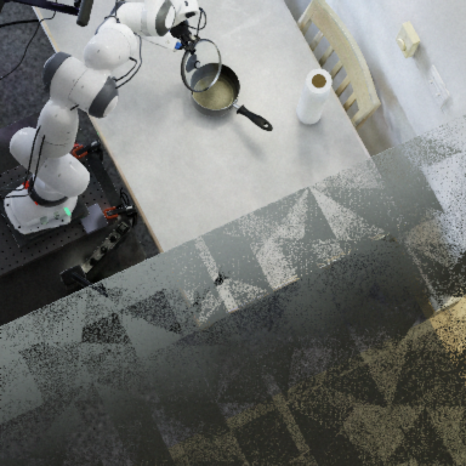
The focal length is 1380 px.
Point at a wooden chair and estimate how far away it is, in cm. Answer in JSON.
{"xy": [354, 55], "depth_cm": 445.0}
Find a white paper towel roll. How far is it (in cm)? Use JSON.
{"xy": [316, 84], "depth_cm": 434.8}
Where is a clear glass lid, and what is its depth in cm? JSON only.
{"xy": [209, 61], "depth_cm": 439.3}
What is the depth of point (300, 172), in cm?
446.4
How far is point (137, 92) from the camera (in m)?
4.465
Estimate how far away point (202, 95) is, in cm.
448.7
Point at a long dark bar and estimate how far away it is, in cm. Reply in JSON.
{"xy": [115, 234], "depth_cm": 433.3}
